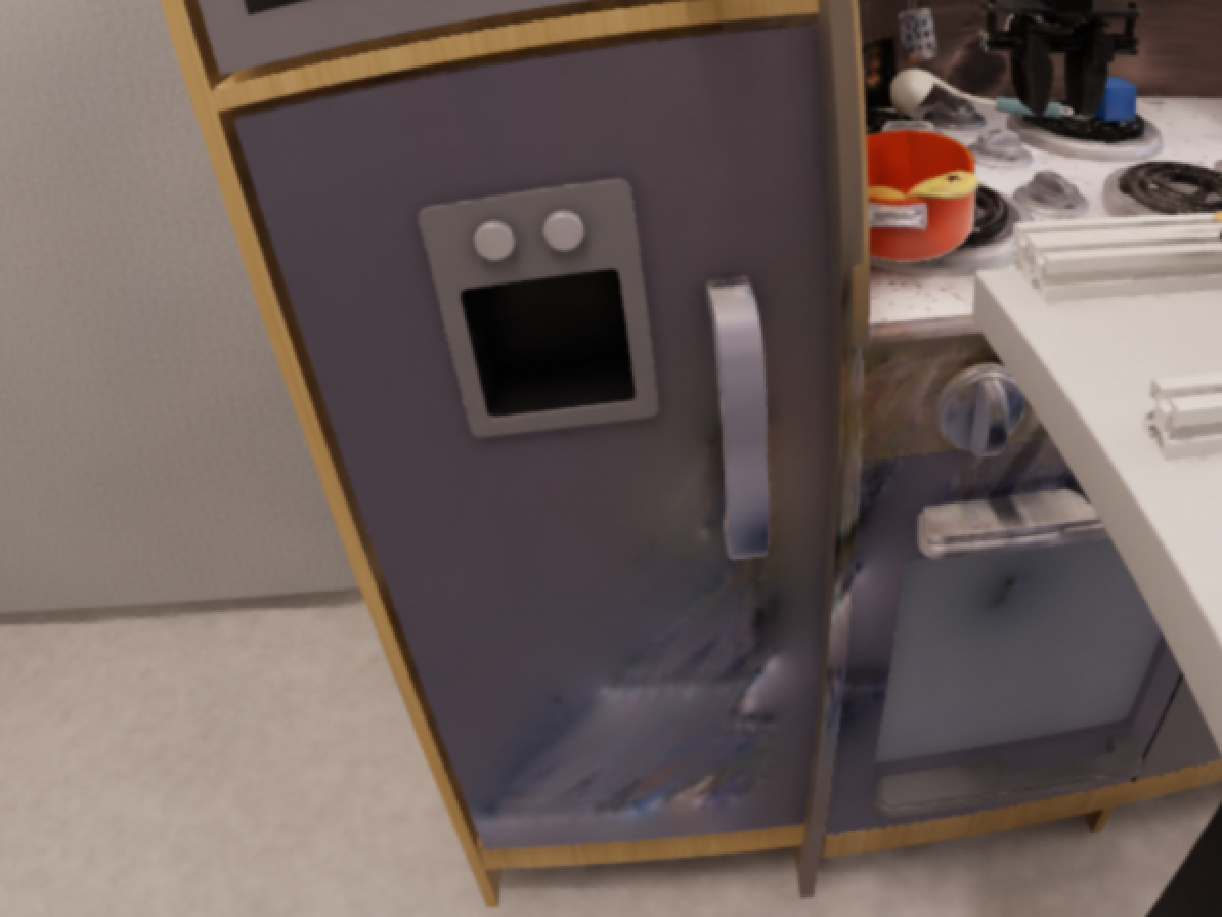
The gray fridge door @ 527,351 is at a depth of 56.7 cm.
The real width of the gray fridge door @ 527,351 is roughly 28.5 cm.
